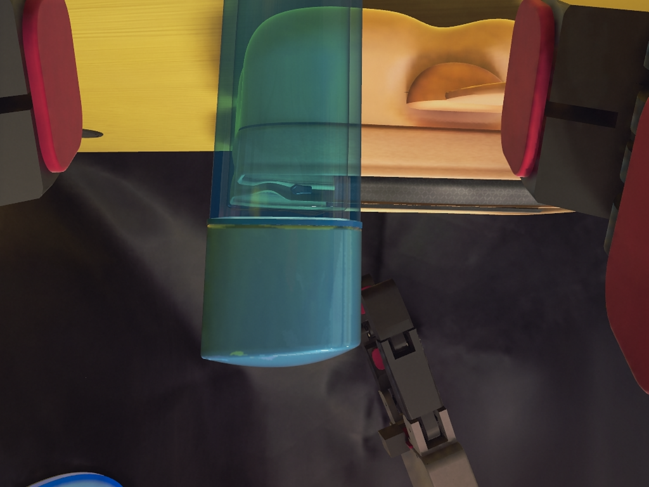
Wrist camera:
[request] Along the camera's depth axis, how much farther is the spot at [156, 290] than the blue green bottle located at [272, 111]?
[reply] 811 millimetres
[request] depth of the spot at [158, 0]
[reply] 315 millimetres
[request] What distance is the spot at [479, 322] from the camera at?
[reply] 1059 millimetres
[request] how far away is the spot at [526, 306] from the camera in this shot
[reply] 1047 millimetres
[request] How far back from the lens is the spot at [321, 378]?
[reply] 1130 millimetres
